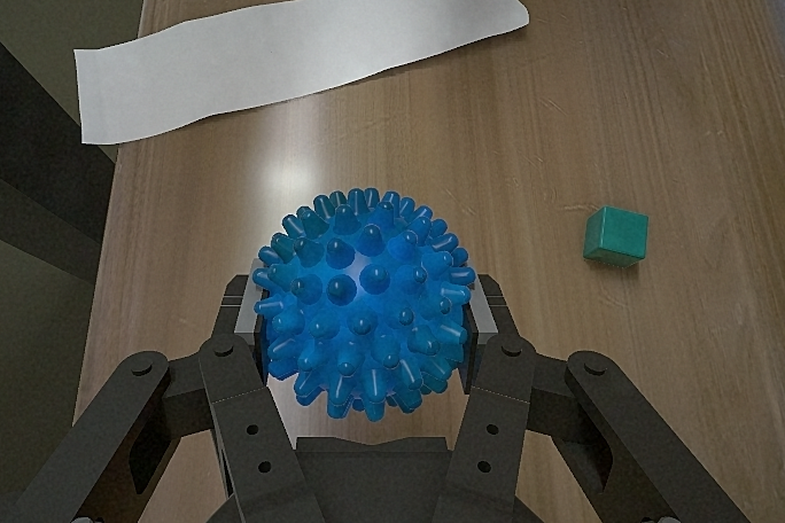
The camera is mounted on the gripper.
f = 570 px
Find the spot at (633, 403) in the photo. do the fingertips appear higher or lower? Higher
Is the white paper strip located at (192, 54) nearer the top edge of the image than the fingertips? Yes
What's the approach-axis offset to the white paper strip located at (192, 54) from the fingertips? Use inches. 9.6 in
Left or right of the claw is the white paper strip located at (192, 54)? Left
